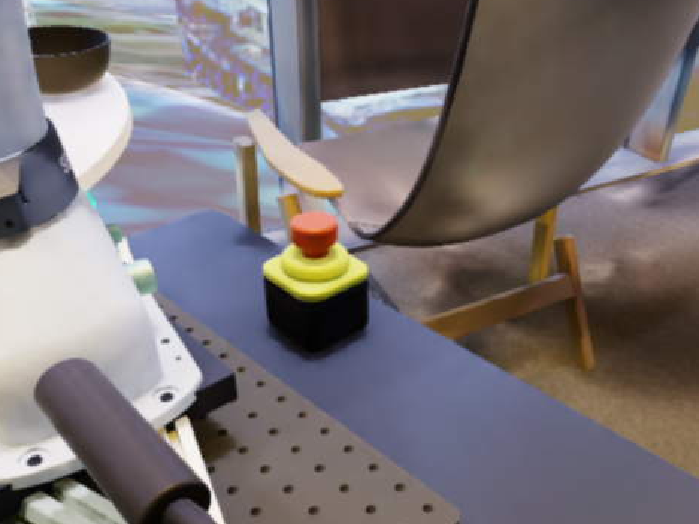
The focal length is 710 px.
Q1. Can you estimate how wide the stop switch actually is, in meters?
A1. 0.089 m

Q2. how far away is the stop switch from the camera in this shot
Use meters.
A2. 0.573 m

